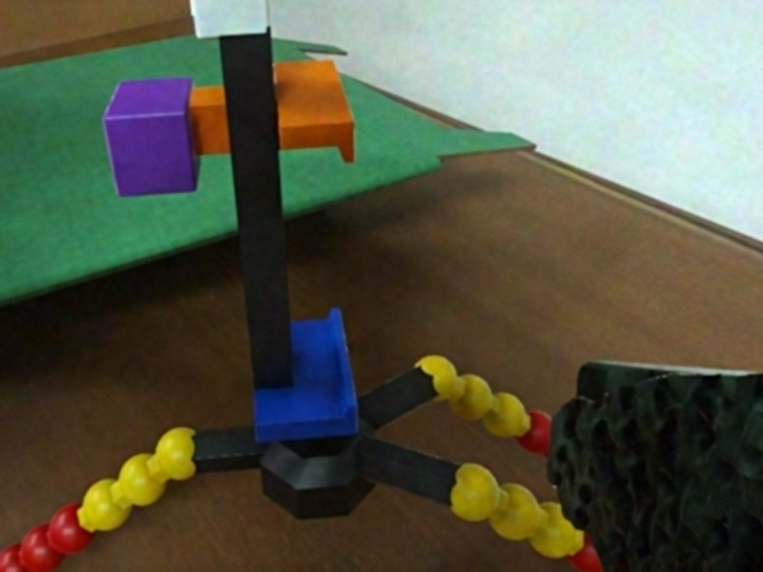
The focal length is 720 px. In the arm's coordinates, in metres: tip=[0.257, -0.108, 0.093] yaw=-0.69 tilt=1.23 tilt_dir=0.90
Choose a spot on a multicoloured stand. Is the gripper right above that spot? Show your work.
Multicoloured stand: pixel (308, 472)
Going straight down, the gripper lands: below the picture
Error right in the picture ≈ 0.002 m
Error up in the picture ≈ 0.061 m
Picture right, in the arm's axes = (cos(yaw), sin(yaw)) = (cos(-0.69), sin(-0.69)) = (0.771, -0.637)
Picture up, in the arm's axes = (-sin(yaw), cos(yaw)) = (0.637, 0.771)
Move = error right × picture right + error up × picture up = 0.002 × (0.771, -0.637) + 0.061 × (0.637, 0.771) = (0.040, 0.046) m
Target = tip + move = (0.257, -0.108) + (0.040, 0.046) = (0.297, -0.062) m
Length of the move = √(0.040² + 0.046²) = 0.061 m
Lined up (within 0.02 m)? 0.061 ≥ 0.02, so no
